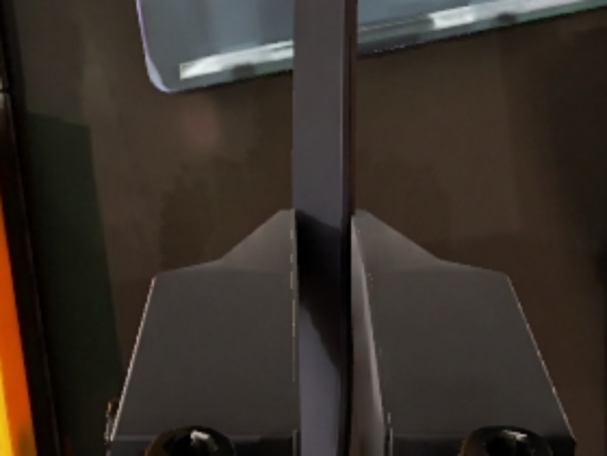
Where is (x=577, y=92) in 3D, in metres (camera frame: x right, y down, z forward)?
(0.047, -0.023, 0.191)

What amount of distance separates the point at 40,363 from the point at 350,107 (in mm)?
93

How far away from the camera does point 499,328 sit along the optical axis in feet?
0.294

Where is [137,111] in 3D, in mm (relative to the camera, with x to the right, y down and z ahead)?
(-28, -20, 191)

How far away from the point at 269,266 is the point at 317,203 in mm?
27

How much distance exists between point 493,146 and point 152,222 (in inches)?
2.35

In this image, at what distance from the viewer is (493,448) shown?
0.069m

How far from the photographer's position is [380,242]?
0.113 metres

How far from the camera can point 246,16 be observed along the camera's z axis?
0.187m

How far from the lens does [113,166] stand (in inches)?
7.57

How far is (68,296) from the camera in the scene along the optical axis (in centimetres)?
19.5

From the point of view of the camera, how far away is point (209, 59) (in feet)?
0.614

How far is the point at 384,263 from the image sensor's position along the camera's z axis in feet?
0.338

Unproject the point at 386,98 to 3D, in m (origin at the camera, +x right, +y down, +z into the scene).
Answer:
(0.014, -0.022, 0.191)

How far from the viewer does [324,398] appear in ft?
0.432
